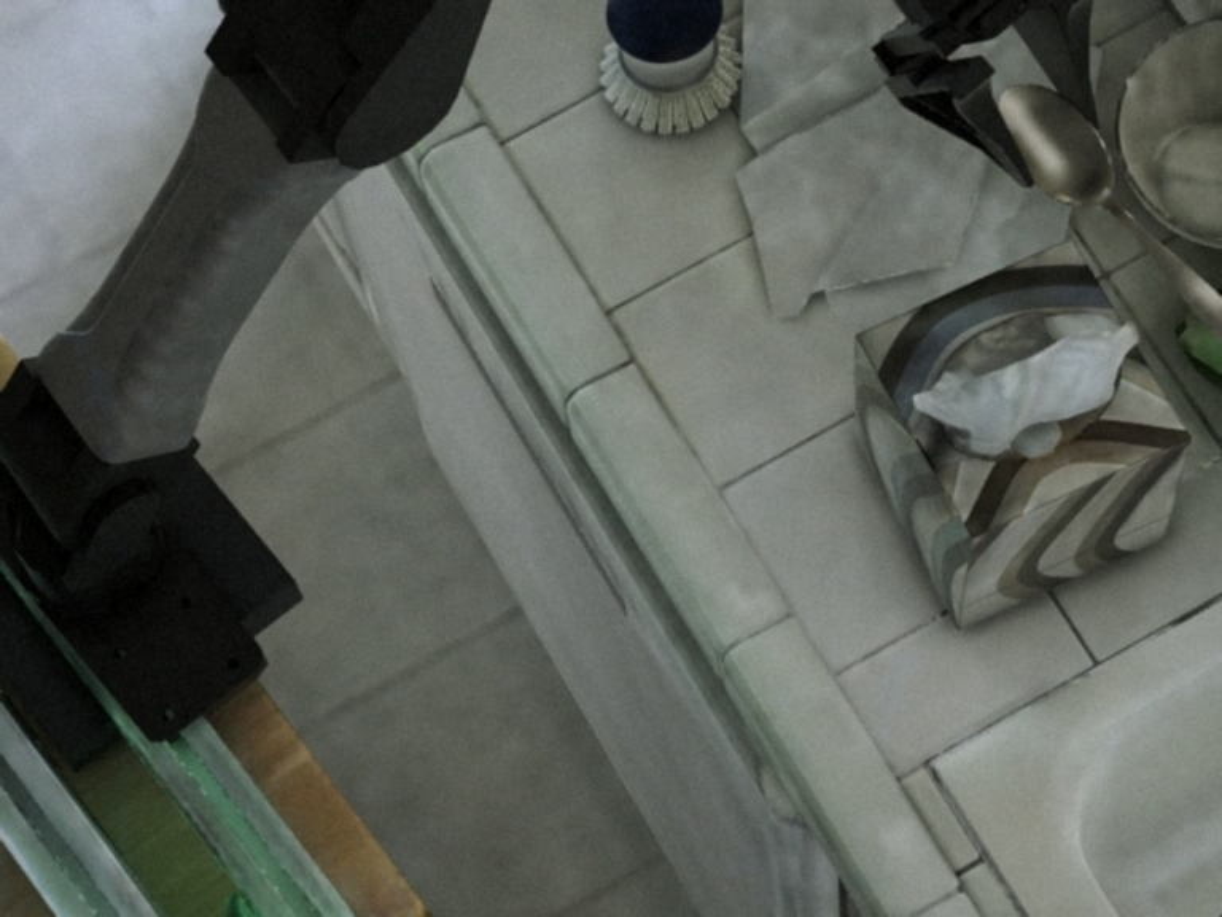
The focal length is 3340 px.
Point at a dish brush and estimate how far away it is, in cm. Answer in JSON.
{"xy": [659, 53], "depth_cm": 165.6}
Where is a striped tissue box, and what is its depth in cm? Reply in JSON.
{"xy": [1085, 492], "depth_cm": 150.3}
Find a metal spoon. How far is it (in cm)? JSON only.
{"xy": [1079, 180], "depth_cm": 160.5}
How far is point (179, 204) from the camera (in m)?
1.420
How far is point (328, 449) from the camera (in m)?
2.661
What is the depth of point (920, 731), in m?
1.594
